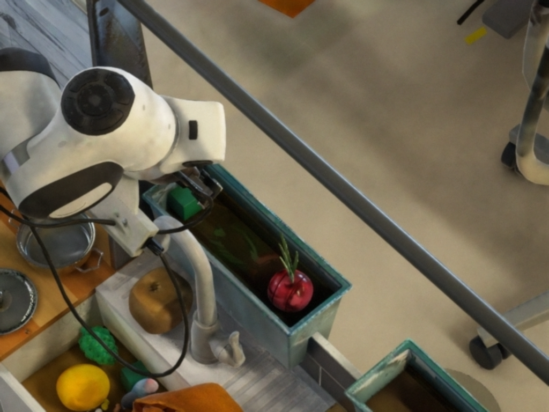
Operator: The spot at (1, 161) is how far from the grey faucet lever at (234, 351)?
Robot: 0.44 meters
Operator: How far away from the viewer does the red radish at (285, 285) sit?
Robot: 1.85 meters
Operator: Which is the more distant of the spot at (1, 161) and the grey faucet lever at (234, 351)?
Robot: The grey faucet lever at (234, 351)
Operator: How far from the grey faucet spout at (198, 258) is the red radish at (285, 285)?
Robot: 0.11 meters
Operator: Range to the spot at (46, 229)?
Robot: 2.09 meters
Operator: camera distance: the grey faucet spout at (198, 258) less than the spot at (532, 174)? (yes/no)
Robot: Yes
